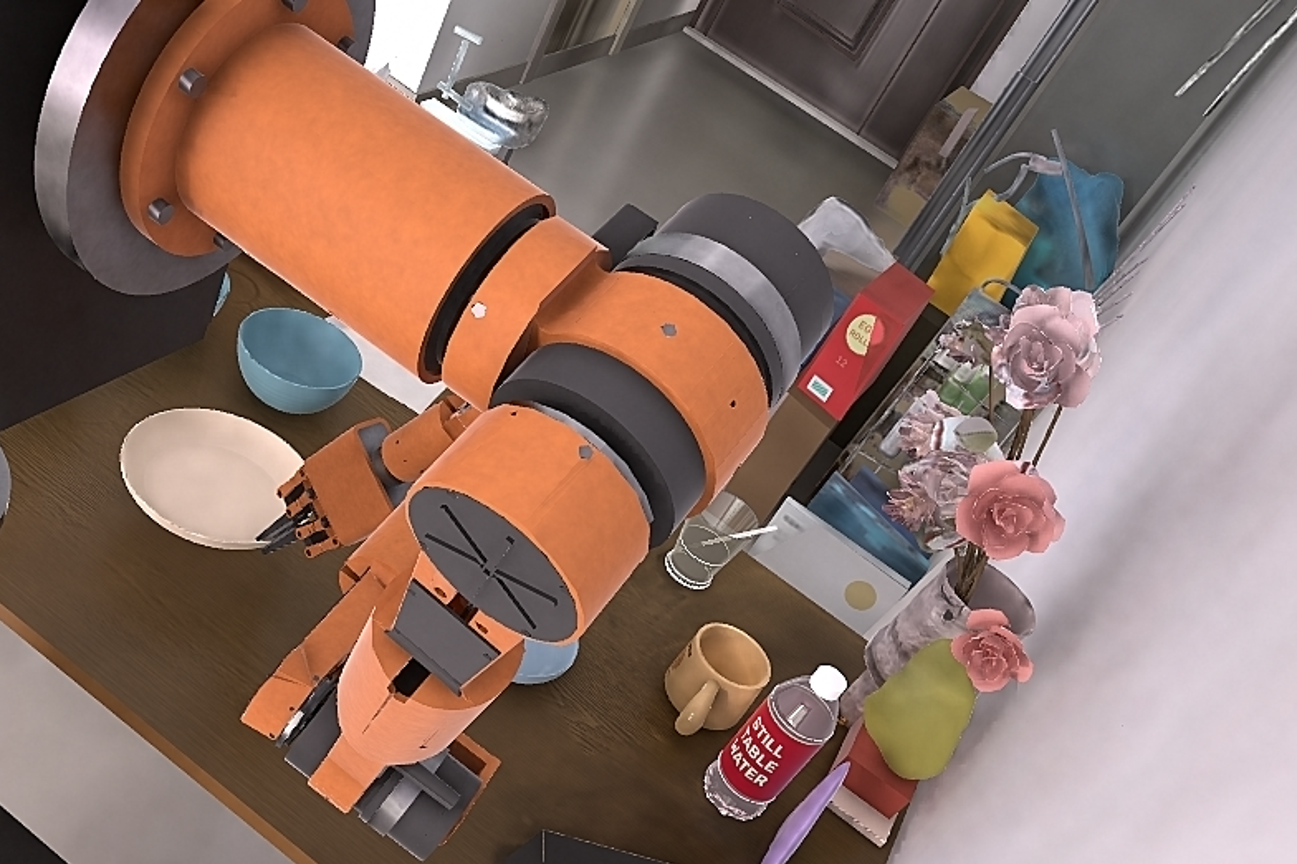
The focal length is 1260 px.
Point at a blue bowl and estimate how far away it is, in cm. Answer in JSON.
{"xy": [320, 369], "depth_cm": 149.3}
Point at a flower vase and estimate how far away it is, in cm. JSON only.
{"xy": [1052, 361], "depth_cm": 117.4}
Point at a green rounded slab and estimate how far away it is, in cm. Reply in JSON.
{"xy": [899, 720], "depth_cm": 130.3}
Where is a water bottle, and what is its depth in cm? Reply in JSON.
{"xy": [793, 702], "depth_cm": 118.7}
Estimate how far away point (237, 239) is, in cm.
46.7
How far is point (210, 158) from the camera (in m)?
0.446
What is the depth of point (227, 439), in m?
1.290
